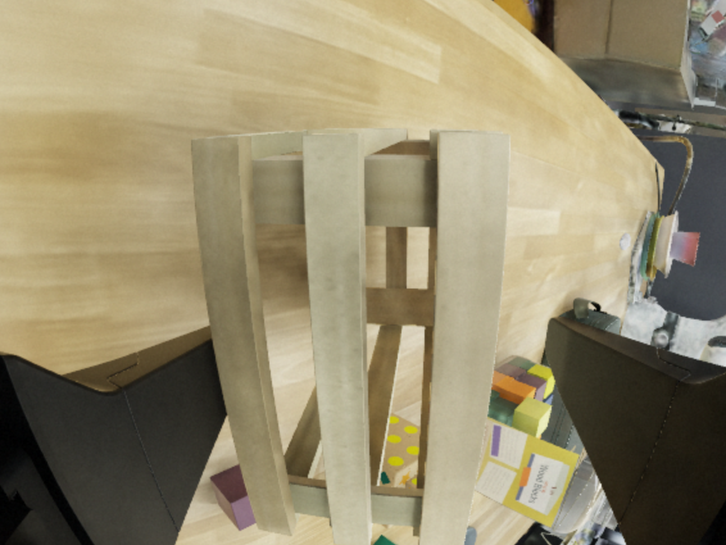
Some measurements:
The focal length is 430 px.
[INFO] the point at (249, 12) offset from the fingertips along pointing direction (m): 0.094
[INFO] the point at (136, 137) offset from the fingertips along pointing direction (m): 0.056
[INFO] left or right from the fingertips to the point at (249, 12): left
[INFO] TCP centering move for the point at (136, 137) (m; positive means right and up): -0.104, 0.055
